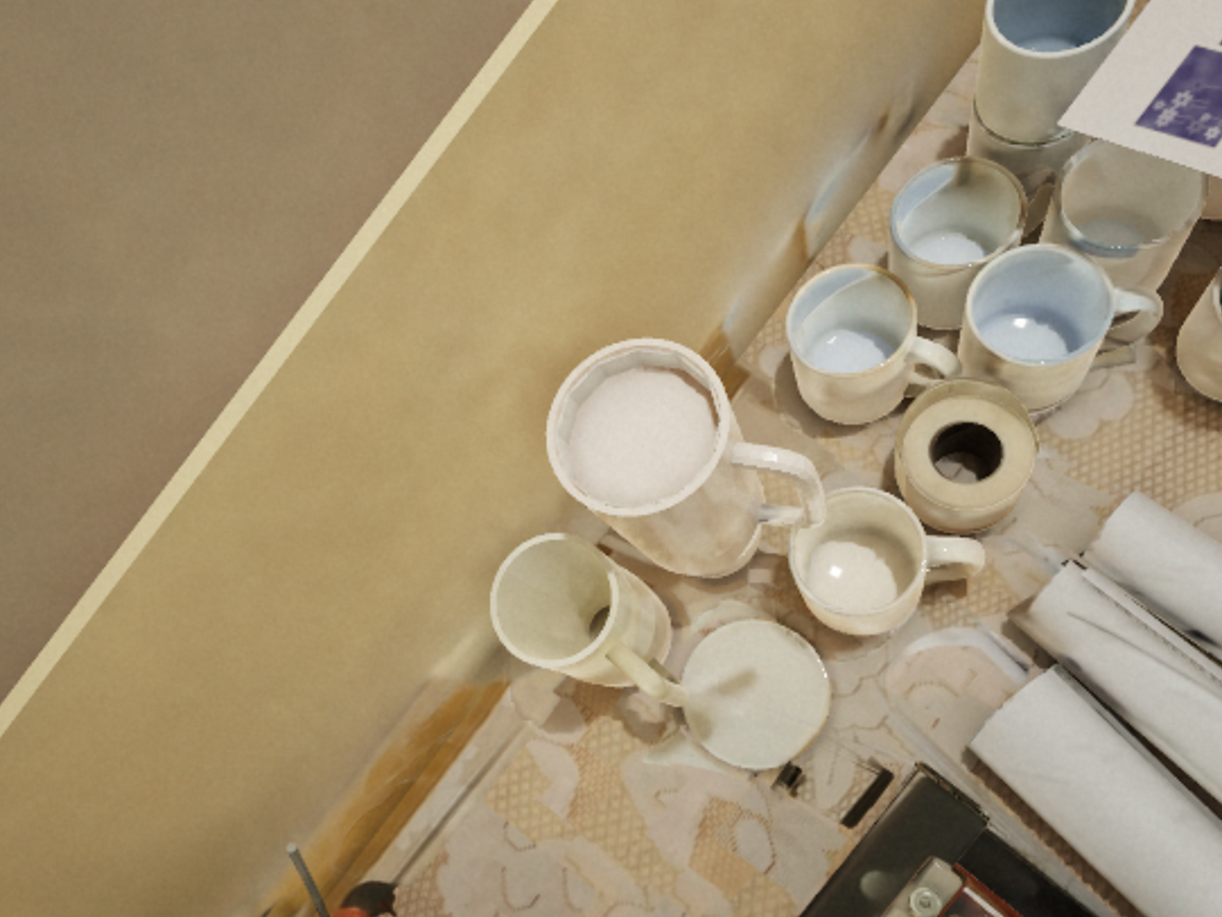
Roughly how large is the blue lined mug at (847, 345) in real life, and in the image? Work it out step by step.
Real size ≈ 8.6 cm
Endpoints: (795, 372), (916, 311)
Apparent size = sqrt((916 - 795)^2 + (372 - 311)^2) = 136 px
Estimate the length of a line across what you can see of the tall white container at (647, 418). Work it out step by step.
Real size ≈ 9.0 cm
Endpoints: (579, 487), (697, 369)
Apparent size = sqrt((697 - 579)^2 + (487 - 369)^2) = 167 px
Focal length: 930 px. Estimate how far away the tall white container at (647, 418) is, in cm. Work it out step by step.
Distance from the camera = focal length * real size / apparent size = 930 * 9.0 / 167 = 50.1 cm
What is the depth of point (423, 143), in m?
0.376
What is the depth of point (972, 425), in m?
0.606
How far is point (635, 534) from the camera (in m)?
0.522
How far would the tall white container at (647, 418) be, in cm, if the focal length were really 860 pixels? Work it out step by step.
Distance from the camera = focal length * real size / apparent size = 860 * 9.0 / 167 = 46.3 cm
